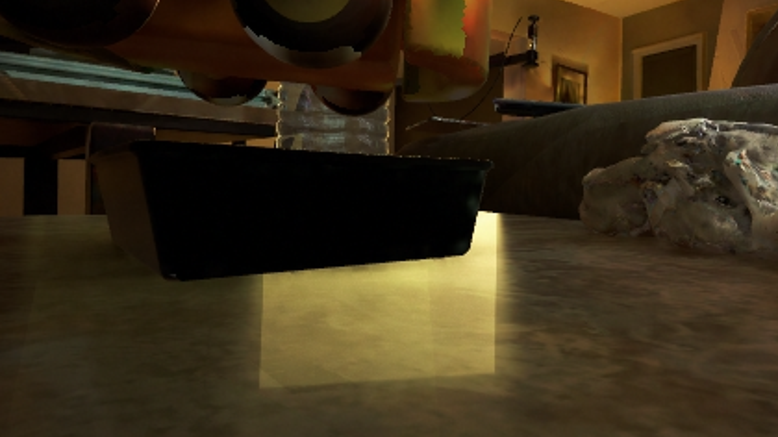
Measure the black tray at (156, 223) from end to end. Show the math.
True size ~ 17.9 cm
Edges: (106, 211), (477, 211)
Size in pixels = 477 - 106 = 371 px
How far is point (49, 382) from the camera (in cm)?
9.9
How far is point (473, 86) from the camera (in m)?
0.137
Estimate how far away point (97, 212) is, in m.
0.696
